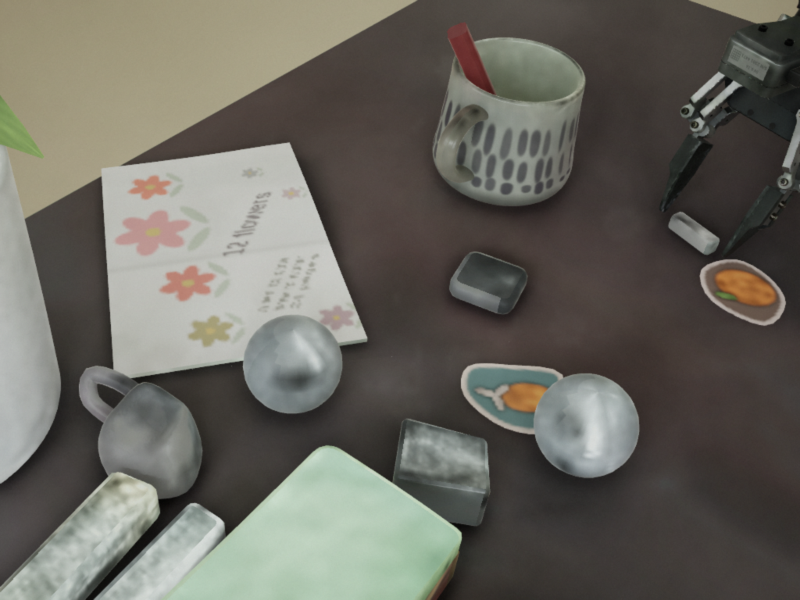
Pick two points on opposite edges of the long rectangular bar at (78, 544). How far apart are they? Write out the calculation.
Real size ~ 3.2 cm
Edge pixels: (59, 526), (107, 573)
Apparent size = sqrt((107 - 59)**2 + (573 - 526)**2) = 67 px
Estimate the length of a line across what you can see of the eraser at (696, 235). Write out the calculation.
Real size ~ 4.0 cm
Edge pixels: (671, 217), (715, 249)
Apparent size = sqrt((715 - 671)**2 + (249 - 217)**2) = 54 px
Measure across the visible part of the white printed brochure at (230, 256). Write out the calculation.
Real size ~ 14.7 cm
Edge pixels: (107, 274), (329, 242)
Apparent size = sqrt((329 - 107)**2 + (274 - 242)**2) = 224 px
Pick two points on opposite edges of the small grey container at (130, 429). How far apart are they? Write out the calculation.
Real size ~ 6.9 cm
Edge pixels: (86, 409), (200, 462)
Apparent size = sqrt((200 - 86)**2 + (462 - 409)**2) = 126 px
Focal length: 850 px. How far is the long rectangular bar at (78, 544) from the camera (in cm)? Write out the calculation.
Distance = focal length * real size / apparent size = 850 * 3.2 / 67 = 40.6 cm
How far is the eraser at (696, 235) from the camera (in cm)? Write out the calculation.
Distance = focal length * real size / apparent size = 850 * 4.0 / 54 = 63.0 cm
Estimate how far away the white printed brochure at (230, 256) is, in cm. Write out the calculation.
Distance = focal length * real size / apparent size = 850 * 14.7 / 224 = 55.8 cm
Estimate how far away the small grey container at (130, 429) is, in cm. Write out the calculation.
Distance = focal length * real size / apparent size = 850 * 6.9 / 126 = 46.5 cm
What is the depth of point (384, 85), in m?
0.764
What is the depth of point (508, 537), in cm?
44.4
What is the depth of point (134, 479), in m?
0.421
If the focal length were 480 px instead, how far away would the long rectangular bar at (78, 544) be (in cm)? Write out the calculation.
Distance = focal length * real size / apparent size = 480 * 3.2 / 67 = 22.9 cm
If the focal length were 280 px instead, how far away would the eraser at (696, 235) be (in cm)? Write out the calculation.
Distance = focal length * real size / apparent size = 280 * 4.0 / 54 = 20.7 cm
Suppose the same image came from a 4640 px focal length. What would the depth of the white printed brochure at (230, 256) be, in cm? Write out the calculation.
Distance = focal length * real size / apparent size = 4640 * 14.7 / 224 = 304.5 cm
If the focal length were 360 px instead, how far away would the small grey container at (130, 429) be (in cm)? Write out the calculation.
Distance = focal length * real size / apparent size = 360 * 6.9 / 126 = 19.7 cm
